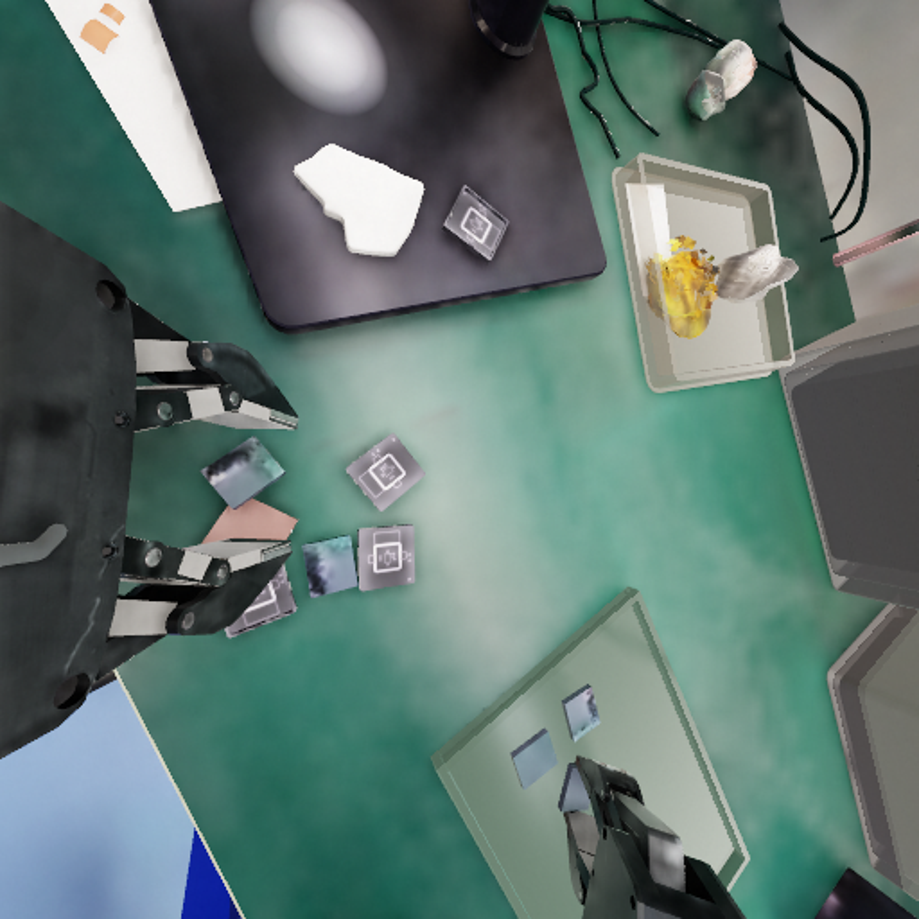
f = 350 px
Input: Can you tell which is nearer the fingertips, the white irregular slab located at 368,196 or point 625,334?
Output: The white irregular slab located at 368,196.
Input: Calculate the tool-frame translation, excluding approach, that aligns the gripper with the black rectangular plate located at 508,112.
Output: Right 118 mm and up 278 mm.
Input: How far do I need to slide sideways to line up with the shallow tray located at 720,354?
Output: Right 347 mm.
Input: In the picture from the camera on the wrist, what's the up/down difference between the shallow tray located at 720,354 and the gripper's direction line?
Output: Up 136 mm.
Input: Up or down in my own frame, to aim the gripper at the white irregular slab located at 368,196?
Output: Up.
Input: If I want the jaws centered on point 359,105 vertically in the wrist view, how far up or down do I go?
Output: Up 238 mm.
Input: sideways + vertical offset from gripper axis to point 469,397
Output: Right 87 mm and up 64 mm.
